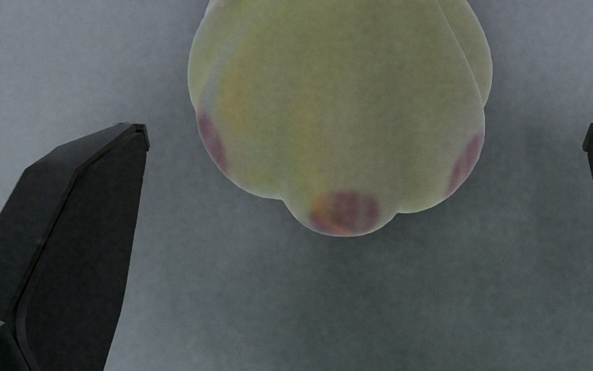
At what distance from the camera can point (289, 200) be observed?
106 mm

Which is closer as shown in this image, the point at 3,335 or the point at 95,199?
the point at 3,335

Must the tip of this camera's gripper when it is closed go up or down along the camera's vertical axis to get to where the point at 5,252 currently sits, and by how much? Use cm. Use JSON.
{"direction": "down", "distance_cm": 1.7}

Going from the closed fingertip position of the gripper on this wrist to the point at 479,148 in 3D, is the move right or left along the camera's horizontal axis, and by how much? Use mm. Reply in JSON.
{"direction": "right", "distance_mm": 20}

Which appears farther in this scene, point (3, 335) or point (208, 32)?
point (208, 32)

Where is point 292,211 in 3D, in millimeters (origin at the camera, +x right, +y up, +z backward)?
(-1, -5, -109)

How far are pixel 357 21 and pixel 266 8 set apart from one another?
0.050 ft

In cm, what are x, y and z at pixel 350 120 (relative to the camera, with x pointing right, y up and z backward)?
(0.8, 1.0, -9.5)

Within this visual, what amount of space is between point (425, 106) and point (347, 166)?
0.053 feet

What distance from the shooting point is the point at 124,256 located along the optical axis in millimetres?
98

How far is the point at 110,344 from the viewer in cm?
9.2

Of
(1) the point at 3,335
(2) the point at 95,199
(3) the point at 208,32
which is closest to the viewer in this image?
(1) the point at 3,335

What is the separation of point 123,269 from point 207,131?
28mm

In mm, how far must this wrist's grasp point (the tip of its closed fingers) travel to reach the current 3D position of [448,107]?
16

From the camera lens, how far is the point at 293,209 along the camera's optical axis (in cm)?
10.7

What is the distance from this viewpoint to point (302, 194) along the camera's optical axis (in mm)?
102

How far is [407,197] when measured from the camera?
0.109 m

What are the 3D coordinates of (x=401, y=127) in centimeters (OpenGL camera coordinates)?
(1.7, 0.9, -9.9)

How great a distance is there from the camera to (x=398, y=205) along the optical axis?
0.355 ft

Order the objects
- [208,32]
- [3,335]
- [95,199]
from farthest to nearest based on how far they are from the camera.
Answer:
[208,32]
[95,199]
[3,335]

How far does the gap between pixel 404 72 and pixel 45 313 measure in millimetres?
62

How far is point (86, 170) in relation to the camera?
0.274 feet

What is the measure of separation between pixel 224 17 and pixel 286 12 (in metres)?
0.015

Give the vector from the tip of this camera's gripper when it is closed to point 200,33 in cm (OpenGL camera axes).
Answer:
(-3.1, 1.8, -0.1)

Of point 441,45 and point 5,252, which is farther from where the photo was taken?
point 441,45

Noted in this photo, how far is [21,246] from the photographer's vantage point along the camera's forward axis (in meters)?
0.070
